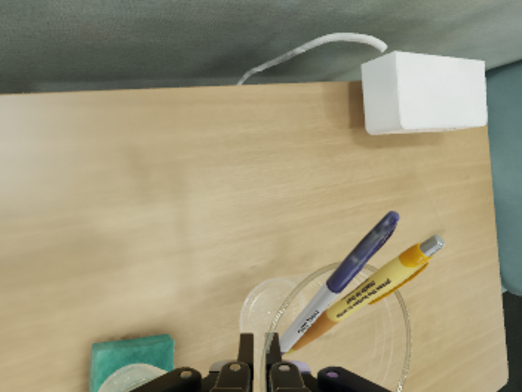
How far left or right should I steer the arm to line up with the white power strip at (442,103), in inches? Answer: Right by 7.1 inches
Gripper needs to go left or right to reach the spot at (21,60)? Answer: Left
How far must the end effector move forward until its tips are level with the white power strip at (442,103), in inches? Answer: 6.6 inches
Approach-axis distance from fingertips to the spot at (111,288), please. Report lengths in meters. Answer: 0.100 meters
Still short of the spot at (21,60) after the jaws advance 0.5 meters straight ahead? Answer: No
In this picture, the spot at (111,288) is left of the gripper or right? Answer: Left
